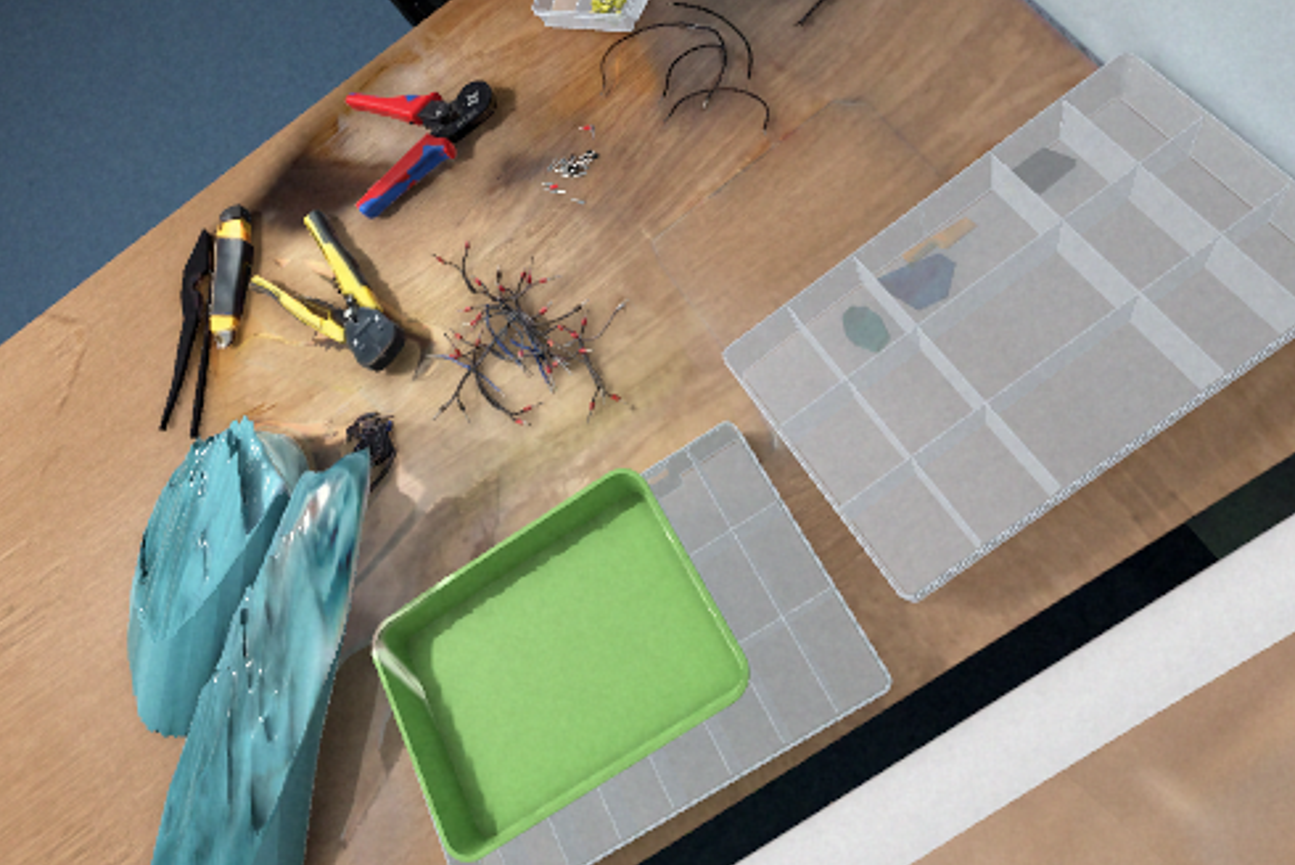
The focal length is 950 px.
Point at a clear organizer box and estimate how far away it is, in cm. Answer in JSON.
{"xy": [960, 366], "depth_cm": 64.7}
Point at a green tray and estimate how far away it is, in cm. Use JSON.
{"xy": [582, 596], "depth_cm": 69.8}
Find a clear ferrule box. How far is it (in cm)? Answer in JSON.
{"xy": [561, 6], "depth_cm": 94.3}
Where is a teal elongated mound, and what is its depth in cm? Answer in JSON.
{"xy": [236, 747], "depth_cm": 74.0}
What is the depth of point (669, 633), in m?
0.668
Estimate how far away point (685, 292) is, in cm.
79.8
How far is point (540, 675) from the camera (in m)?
0.690
